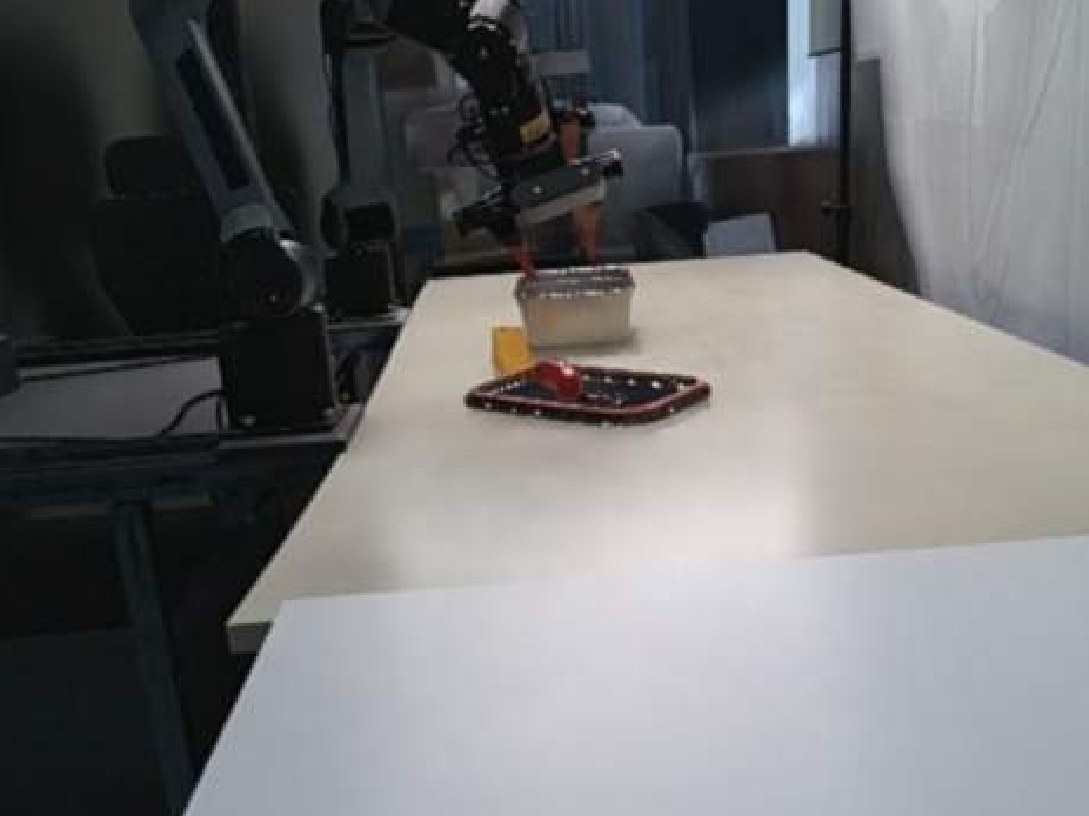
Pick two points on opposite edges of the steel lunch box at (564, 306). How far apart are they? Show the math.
Actual size ≈ 13.3 cm
Edges: (520, 310), (629, 302)
Size in the image = √((629 − 520)² + (310 − 302)²) = 109 px
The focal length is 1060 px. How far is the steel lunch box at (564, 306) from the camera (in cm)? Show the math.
Depth = focal length × actual size ÷ size in the image = 1060 × 13.3 ÷ 109 = 129.3 cm
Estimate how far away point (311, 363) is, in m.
0.922
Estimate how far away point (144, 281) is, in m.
2.449
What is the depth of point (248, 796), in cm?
42.9
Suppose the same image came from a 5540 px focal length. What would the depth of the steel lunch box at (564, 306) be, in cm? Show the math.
Depth = focal length × actual size ÷ size in the image = 5540 × 13.3 ÷ 109 = 676.0 cm
